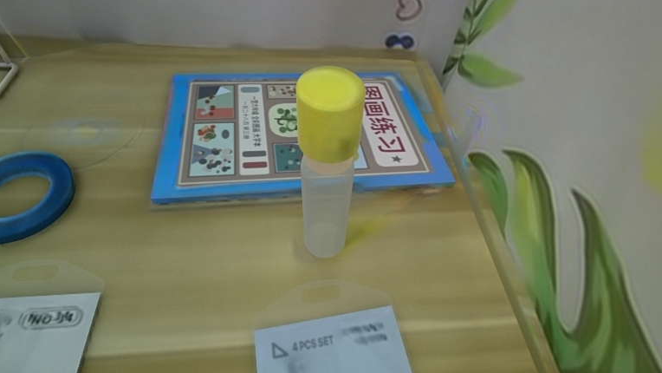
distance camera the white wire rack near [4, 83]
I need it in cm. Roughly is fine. approximately 30 cm
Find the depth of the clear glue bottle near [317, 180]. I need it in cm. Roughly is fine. approximately 17 cm
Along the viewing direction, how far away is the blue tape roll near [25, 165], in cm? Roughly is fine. approximately 25 cm
